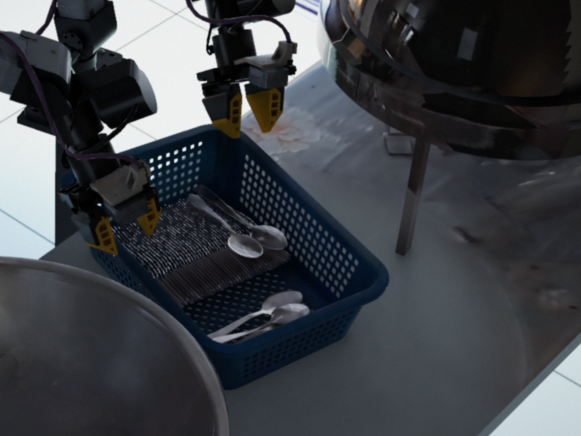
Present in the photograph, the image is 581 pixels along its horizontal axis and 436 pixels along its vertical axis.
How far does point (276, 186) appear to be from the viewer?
2.287m

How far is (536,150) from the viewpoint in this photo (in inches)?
85.48

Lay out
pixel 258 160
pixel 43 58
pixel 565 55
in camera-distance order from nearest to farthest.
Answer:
pixel 43 58 < pixel 565 55 < pixel 258 160

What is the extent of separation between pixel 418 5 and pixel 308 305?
0.425 meters

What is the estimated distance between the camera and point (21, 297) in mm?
2066

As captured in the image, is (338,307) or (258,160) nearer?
(338,307)

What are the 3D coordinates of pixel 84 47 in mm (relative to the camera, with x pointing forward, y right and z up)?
(2423, -298, 247)

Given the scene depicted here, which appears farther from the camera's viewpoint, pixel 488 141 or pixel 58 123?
pixel 488 141

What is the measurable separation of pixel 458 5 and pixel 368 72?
158mm

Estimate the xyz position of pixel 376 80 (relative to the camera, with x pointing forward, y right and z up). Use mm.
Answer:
(2197, 113, 181)

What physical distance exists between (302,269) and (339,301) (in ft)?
0.608

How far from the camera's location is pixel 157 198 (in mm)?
2083

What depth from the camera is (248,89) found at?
7.680 feet

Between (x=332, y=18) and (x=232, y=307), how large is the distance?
42.2 cm

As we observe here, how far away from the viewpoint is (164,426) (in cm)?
198.3

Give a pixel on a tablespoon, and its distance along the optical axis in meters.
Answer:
(266,237), 2.263 meters

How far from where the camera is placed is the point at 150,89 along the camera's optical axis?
2.039 meters

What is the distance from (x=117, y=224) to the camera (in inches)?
90.90
